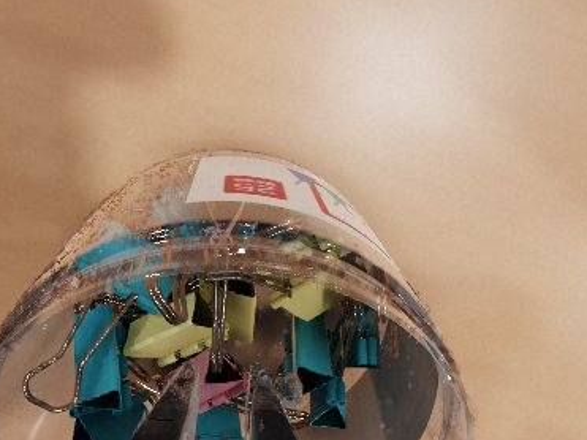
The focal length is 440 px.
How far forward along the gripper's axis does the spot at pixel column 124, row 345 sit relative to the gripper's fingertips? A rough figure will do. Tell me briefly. About 2 cm along the axis.
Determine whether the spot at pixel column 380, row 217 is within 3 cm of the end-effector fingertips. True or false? False
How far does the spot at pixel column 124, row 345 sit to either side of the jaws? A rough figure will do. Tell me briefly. It's 3 cm left.
